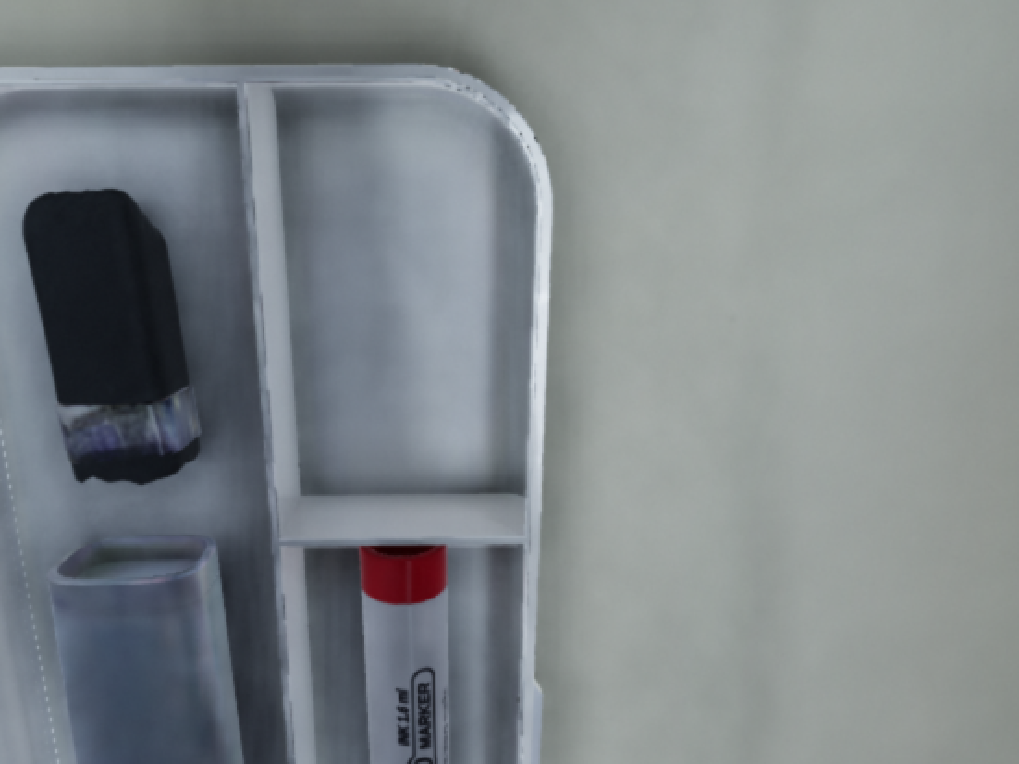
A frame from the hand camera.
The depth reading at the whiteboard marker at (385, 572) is 0.10 m.
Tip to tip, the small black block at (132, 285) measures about 0.04 m.
